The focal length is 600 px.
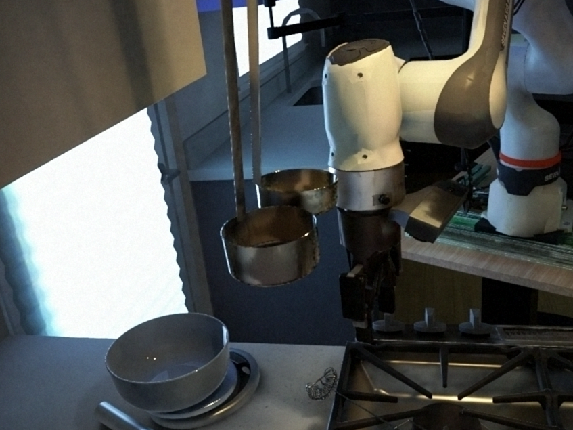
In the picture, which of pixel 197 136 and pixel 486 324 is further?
pixel 197 136

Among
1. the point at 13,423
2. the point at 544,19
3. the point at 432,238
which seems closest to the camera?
the point at 432,238

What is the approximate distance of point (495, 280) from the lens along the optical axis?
1228 millimetres

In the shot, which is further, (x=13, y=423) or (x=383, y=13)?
(x=383, y=13)

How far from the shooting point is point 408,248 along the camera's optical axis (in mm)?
1336

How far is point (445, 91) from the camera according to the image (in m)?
0.66

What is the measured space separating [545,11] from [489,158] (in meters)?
0.81

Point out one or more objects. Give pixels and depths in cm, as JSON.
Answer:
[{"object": "range knob", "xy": [433, 325], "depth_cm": 96.3}, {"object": "metal ladle", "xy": [318, 198], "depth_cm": 46.2}, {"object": "bowl", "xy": [163, 359], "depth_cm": 94.2}, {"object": "metal mill", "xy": [126, 428], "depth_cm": 83.3}, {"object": "wire coil utensil", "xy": [396, 428], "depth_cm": 73.7}]

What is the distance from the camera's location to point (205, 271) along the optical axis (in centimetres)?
218.9

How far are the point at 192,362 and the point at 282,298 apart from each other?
1.25 metres

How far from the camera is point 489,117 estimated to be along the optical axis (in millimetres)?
657

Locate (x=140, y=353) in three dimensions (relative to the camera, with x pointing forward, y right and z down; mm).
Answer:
(931, -226, 213)

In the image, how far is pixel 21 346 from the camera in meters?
1.12

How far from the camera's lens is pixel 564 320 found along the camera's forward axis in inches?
91.39

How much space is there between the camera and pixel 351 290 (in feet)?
2.27

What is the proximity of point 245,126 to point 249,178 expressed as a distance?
1.997ft

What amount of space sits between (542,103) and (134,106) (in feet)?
4.10

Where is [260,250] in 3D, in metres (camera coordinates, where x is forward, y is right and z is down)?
(0.390, -0.017, 0.023)
